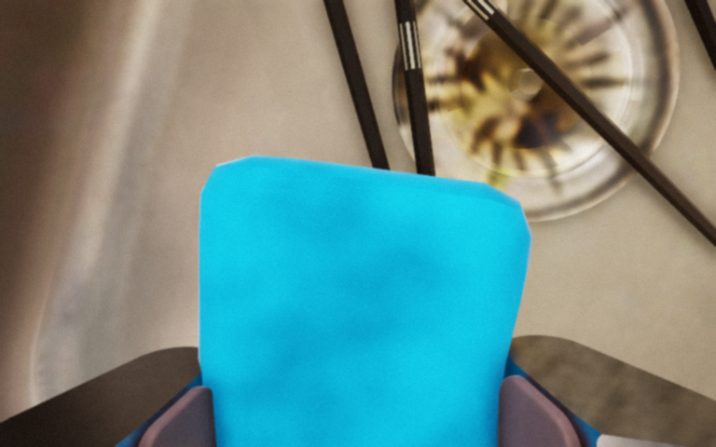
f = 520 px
For my depth test, please say which of point (344, 333) and point (603, 62) is the farther object. Return JSON. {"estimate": "point (603, 62)"}
How far from the camera would you say the dark chopstick seen at (340, 22) is? Give it in inches. Return JSON. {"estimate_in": 8.2}
Need depth of point (23, 237) from the camera. Give it in inches. Return JSON. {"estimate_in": 7.9}
